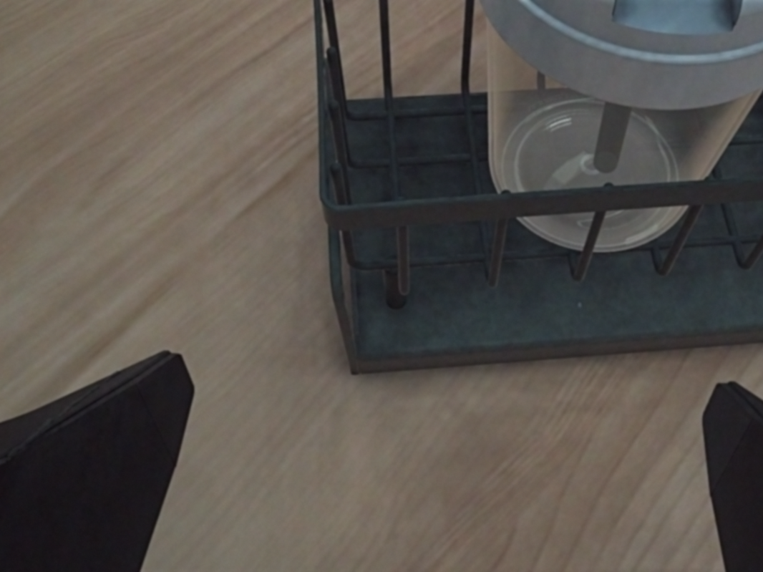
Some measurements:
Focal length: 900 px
[request] side-to-side offset of the point at <170, 121> from fingertips
Measure in cm.
[reply] 12.4 left
[request] Which is closer to the end-of-arm tool, the point at <649, 530> or the point at <645, 197>?
[reply] point at <645, 197>
[request] Give the along-axis distance from the fingertip plane to the point at <170, 121>. Measure in cm. Leave out the unit.
[reply] 19.1
